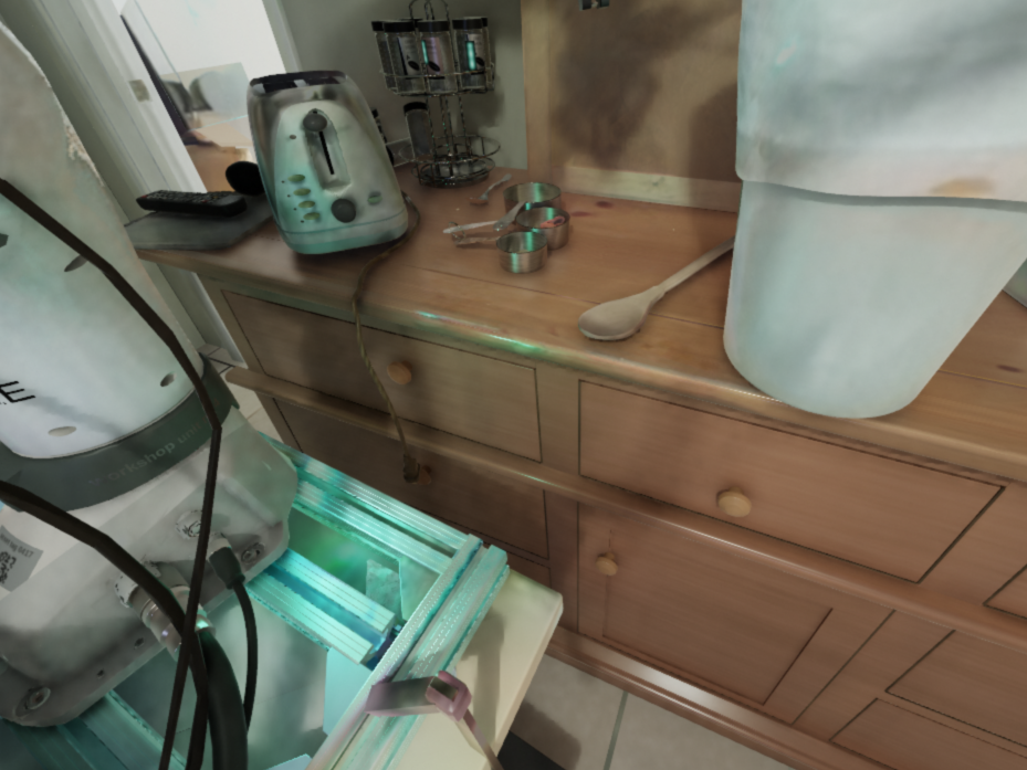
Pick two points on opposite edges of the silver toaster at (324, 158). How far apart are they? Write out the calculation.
Real span ≈ 14.4 cm
Endpoints: (259, 175), (384, 144)
Span in the image = sqrt((384 - 259)^2 + (175 - 144)^2) = 129 px
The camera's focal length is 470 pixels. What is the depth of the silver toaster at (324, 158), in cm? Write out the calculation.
Distance from the camera = focal length * real span / span in the image = 470 * 14.4 / 129 = 52.5 cm
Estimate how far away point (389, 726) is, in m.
0.291
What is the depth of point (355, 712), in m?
0.297
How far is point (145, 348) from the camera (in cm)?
29.2
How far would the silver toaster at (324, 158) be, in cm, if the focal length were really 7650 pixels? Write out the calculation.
Distance from the camera = focal length * real span / span in the image = 7650 * 14.4 / 129 = 854.0 cm
